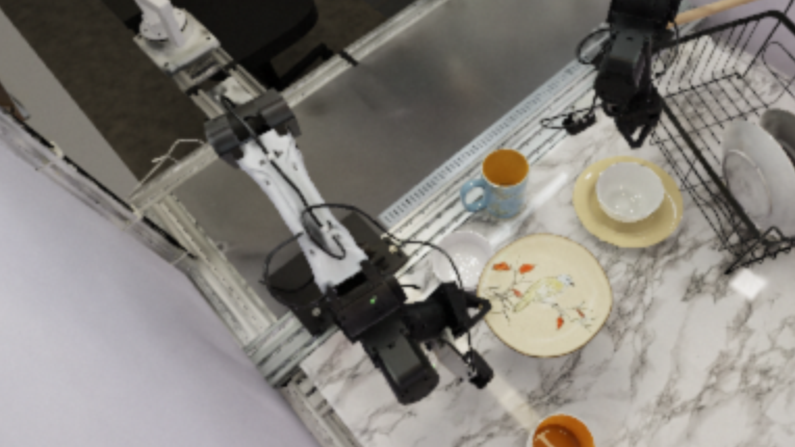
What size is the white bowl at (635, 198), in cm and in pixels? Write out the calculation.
Real size ≈ 11.4 cm
Opposite edges: (597, 192), (663, 192)
Apparent size = 663 - 597 = 66 px
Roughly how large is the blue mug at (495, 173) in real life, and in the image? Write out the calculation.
Real size ≈ 12.7 cm
Opposite edges: (491, 215), (499, 147)
Apparent size = √((499 - 491)² + (215 - 147)²) = 68 px
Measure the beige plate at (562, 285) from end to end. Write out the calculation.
Real size ≈ 19.3 cm
Opposite edges: (499, 250), (589, 340)
Apparent size = √((589 - 499)² + (340 - 250)²) = 127 px
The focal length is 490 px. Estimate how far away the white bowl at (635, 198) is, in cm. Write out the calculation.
Distance = focal length · real size / apparent size = 490 · 11.4 / 66 = 84.6 cm
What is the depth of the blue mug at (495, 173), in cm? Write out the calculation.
Distance = focal length · real size / apparent size = 490 · 12.7 / 68 = 91.5 cm
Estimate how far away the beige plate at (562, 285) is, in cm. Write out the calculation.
Distance = focal length · real size / apparent size = 490 · 19.3 / 127 = 74.5 cm
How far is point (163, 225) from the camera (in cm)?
99.6
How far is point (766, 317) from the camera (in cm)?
83.5
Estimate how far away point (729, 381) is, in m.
0.79
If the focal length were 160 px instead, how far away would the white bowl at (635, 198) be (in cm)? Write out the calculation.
Distance = focal length · real size / apparent size = 160 · 11.4 / 66 = 27.6 cm
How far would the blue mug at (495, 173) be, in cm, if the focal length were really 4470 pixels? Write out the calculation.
Distance = focal length · real size / apparent size = 4470 · 12.7 / 68 = 834.8 cm
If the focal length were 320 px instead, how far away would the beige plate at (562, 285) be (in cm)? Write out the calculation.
Distance = focal length · real size / apparent size = 320 · 19.3 / 127 = 48.6 cm
